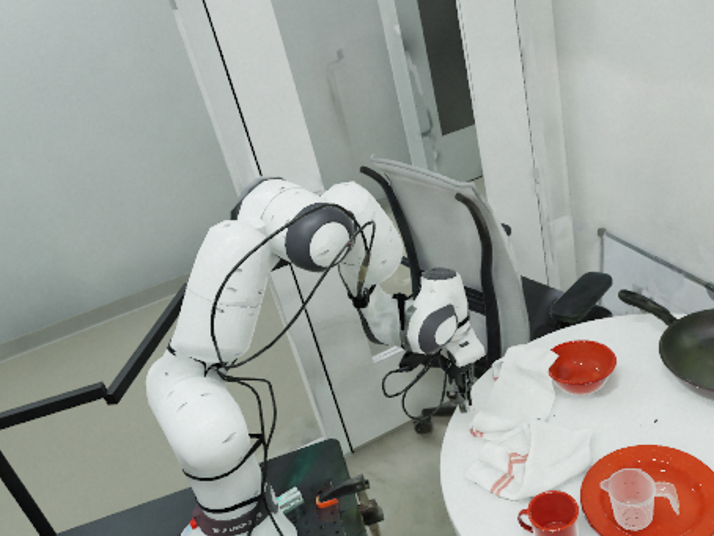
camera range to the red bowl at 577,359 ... 1.7 metres
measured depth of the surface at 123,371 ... 1.5 metres
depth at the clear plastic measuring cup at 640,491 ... 1.3 metres
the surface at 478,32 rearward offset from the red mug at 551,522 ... 1.0 metres
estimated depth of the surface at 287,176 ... 2.2 metres
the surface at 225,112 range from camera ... 2.1 metres
